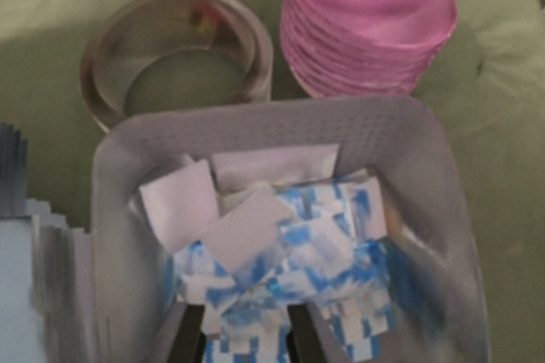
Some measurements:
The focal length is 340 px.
Question: How big is the gap between the gripper tips and the small flat rectangle at pixel column 366, row 214 in meters? Leave out the unit.
Answer: 0.076

Question: To get the spot at pixel column 282, row 224 straight ahead of the gripper, up or down in its camera view?
Answer: up

Question: The gripper needs to line up with the spot at pixel column 386, row 348; what side-to-side move does that take in meters? Leave out the unit. Positive means left.
Answer: -0.070

Question: Forward distance along the gripper's axis, fingertips to the spot at pixel column 282, row 224 in meters? Leave out the unit.
Answer: 0.023

Question: Could you tell me how far to the left or right the spot at pixel column 282, row 224 is from the fingers in meters? Leave out the unit. Use signs: + is left.
Answer: -0.017

